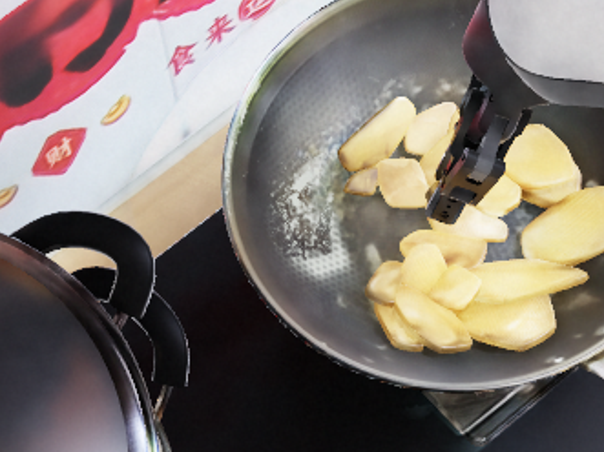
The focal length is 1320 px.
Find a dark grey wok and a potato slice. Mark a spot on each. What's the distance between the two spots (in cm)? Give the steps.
Dark grey wok: at (294, 130), depth ≈ 98.0 cm
Potato slice: at (495, 325), depth ≈ 91.8 cm
Gap in the image plane ≈ 19.8 cm
Depth gap = 98.0 - 91.8 = 6.2 cm
Total distance = √(gap in the image plane² + depth gap²) = √(19.8² + 6.2²) = 20.7 cm
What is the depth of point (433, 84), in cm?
99.7
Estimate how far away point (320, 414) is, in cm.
100.8
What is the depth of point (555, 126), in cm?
97.3
